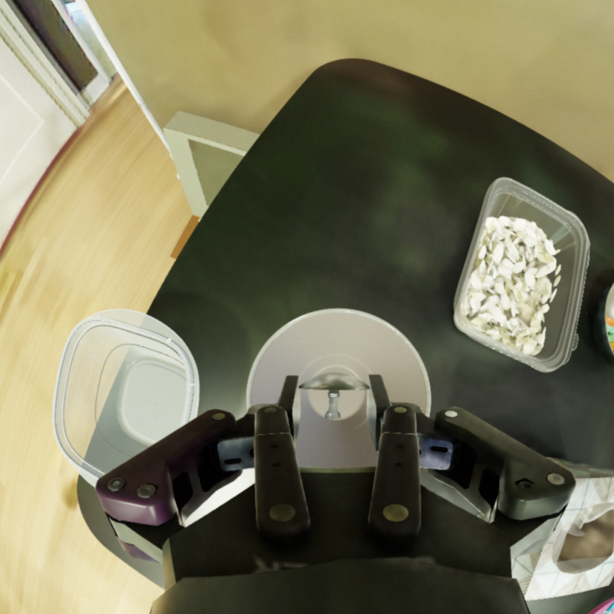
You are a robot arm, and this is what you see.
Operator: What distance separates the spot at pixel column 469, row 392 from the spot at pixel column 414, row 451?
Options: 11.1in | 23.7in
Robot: 11.1in
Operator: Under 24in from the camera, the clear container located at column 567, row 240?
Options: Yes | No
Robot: Yes
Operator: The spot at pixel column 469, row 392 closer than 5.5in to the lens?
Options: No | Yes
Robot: No
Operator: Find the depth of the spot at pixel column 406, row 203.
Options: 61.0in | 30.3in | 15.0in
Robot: 15.0in
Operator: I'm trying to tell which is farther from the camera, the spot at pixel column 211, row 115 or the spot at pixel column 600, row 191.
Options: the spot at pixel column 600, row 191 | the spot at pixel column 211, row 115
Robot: the spot at pixel column 211, row 115
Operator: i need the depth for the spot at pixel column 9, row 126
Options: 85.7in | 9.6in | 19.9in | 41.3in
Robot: 41.3in
